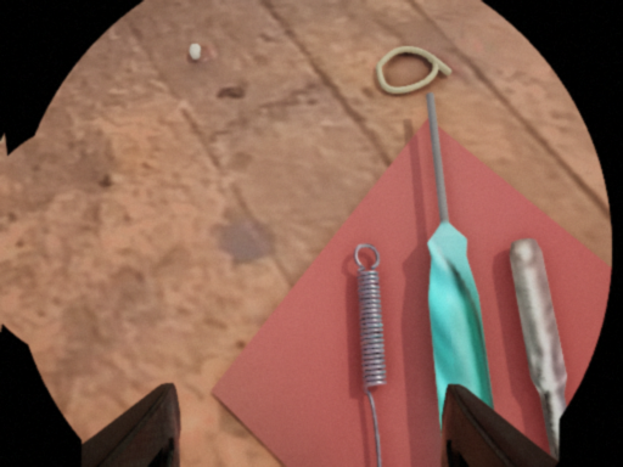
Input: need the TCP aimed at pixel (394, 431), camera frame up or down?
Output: down
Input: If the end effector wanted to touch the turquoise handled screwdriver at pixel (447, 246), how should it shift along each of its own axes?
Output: 79 millimetres right; 28 millimetres down; 149 millimetres forward
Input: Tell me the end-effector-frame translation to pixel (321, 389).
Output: 7 millimetres right; 99 millimetres down; 111 millimetres forward
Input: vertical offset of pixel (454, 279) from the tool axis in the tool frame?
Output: 41 millimetres down
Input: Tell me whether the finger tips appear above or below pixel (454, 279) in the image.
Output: below
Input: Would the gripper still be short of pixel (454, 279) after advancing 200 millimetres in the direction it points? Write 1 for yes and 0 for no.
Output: 0
